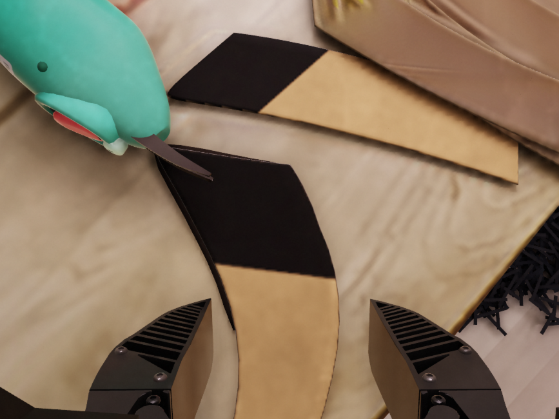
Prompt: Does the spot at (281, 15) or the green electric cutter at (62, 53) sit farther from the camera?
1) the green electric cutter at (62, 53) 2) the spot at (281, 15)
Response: 2

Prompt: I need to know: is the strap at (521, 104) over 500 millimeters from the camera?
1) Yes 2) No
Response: 2

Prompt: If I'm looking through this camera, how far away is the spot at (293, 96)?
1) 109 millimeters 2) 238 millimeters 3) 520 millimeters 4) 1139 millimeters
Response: 2

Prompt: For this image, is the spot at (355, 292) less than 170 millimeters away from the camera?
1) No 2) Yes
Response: 1

